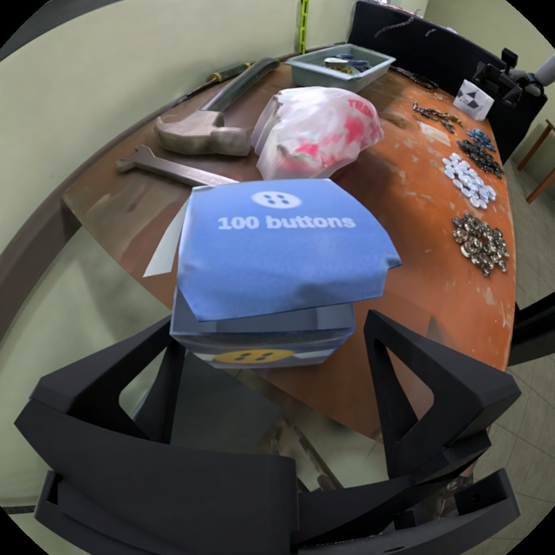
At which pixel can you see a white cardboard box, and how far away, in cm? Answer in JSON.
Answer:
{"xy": [475, 98], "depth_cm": 32.4}

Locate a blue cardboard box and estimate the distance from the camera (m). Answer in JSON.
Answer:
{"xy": [237, 276], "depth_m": 0.071}

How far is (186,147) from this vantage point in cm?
21.2

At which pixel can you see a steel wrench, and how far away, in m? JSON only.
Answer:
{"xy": [187, 176], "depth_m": 0.197}

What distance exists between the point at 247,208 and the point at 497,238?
27.2 centimetres

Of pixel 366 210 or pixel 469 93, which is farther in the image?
pixel 469 93

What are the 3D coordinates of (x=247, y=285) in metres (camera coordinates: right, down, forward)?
(-0.009, 0.002, 0.071)

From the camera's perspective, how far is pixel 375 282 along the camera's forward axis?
74mm

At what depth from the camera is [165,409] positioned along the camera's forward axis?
8.6cm

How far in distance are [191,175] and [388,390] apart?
0.215 m

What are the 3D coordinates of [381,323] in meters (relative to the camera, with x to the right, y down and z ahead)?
(0.044, 0.019, 0.097)

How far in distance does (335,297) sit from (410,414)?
0.066m

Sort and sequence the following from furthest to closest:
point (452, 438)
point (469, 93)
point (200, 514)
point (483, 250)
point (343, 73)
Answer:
point (469, 93), point (343, 73), point (483, 250), point (452, 438), point (200, 514)

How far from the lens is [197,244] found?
0.075 m

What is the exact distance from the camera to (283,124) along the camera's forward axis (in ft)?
0.572

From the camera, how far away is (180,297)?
9.0cm

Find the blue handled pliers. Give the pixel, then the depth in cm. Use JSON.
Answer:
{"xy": [339, 61], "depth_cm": 29.6}

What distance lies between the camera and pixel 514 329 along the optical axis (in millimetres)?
411

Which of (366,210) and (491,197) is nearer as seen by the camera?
(366,210)

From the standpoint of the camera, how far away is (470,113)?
1.179ft

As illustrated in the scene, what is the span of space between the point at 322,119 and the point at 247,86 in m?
0.217
